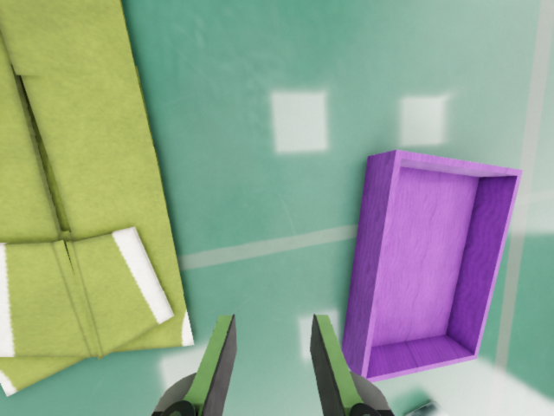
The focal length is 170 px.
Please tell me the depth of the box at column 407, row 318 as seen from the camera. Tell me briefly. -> Depth: 252 mm.
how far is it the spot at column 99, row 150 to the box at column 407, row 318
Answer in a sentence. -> They're about 425 mm apart.
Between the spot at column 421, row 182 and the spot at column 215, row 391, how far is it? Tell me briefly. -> Approximately 291 mm.
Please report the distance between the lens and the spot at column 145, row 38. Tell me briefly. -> Depth: 144 mm.
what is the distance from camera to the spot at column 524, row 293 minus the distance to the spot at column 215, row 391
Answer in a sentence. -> The spot at column 524, row 293 is farther by 256 mm.
